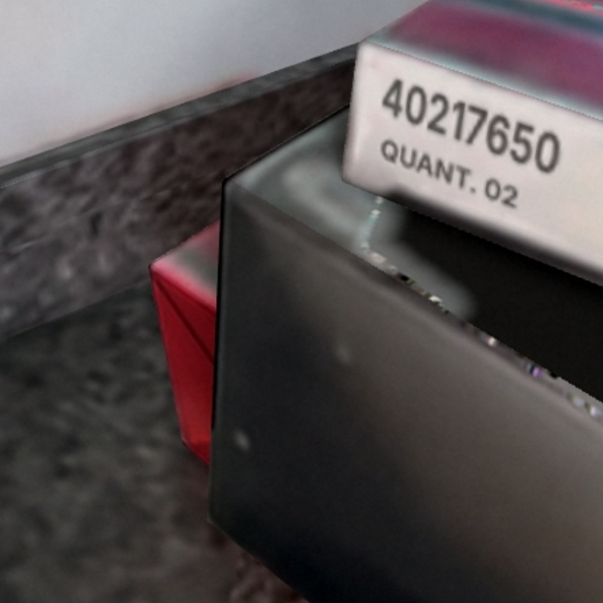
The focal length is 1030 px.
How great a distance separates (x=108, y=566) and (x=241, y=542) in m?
0.080

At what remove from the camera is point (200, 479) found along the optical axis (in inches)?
9.86

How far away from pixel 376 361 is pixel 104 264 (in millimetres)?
165

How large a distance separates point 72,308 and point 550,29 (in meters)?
0.183

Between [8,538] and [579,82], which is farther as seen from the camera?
[8,538]

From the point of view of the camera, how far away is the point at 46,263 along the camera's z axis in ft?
0.926

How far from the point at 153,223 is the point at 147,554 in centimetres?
10.0

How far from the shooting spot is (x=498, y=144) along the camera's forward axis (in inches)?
5.47

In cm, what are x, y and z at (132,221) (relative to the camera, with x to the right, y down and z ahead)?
(-4.7, -2.2, 29.0)

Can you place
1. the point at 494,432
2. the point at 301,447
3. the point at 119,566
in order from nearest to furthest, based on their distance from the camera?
the point at 494,432
the point at 301,447
the point at 119,566

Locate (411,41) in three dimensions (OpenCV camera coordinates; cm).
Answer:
(1.6, -3.7, 14.8)

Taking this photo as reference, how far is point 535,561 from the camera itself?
0.429 feet

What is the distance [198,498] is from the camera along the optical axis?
0.808 feet

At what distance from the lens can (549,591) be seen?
13.0 cm

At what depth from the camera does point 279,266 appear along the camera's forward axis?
15.3cm

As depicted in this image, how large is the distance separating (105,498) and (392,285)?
132mm

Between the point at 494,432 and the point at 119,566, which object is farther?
the point at 119,566

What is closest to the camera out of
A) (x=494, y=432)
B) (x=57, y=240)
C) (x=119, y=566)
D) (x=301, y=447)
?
(x=494, y=432)

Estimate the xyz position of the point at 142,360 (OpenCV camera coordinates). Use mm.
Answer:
(-44, 16, 282)

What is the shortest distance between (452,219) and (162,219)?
16.1cm

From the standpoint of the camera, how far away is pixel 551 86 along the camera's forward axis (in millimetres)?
137

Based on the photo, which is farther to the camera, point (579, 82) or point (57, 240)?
point (57, 240)

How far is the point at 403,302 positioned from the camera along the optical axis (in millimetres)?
140
